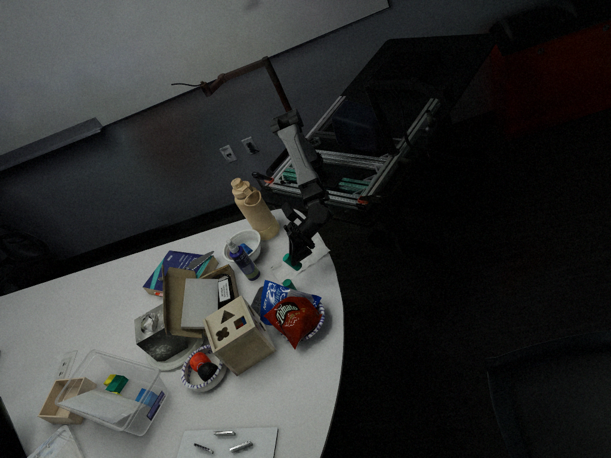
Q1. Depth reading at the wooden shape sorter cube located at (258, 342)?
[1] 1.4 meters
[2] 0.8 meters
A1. 1

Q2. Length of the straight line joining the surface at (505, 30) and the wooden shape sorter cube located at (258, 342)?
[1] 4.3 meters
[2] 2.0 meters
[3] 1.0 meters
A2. 2

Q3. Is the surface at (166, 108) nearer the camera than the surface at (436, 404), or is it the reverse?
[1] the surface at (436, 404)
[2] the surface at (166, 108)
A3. 1

